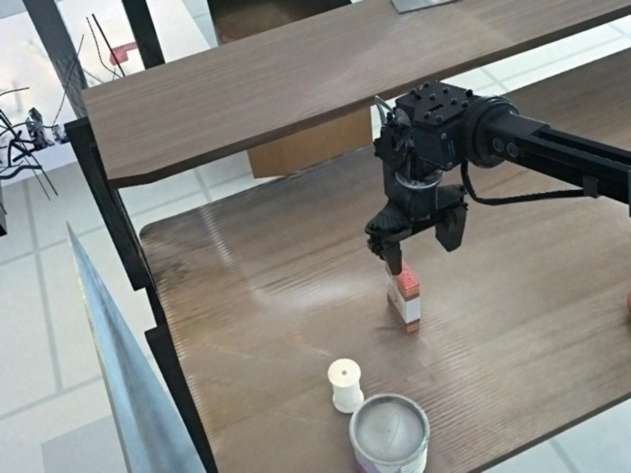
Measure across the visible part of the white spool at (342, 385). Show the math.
Physical span ≈ 2.5 cm
Endpoints: (332, 387), (358, 384)
Span in pixels = √((358 - 332)² + (387 - 384)²) = 26 px
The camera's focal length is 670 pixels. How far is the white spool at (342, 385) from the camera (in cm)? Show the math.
Distance = focal length × physical span / span in pixels = 670 × 2.5 / 26 = 64.4 cm
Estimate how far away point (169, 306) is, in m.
0.761
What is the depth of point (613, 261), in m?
0.731
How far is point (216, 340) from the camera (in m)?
0.722
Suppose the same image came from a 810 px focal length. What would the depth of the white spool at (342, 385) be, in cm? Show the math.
Distance = focal length × physical span / span in pixels = 810 × 2.5 / 26 = 77.9 cm
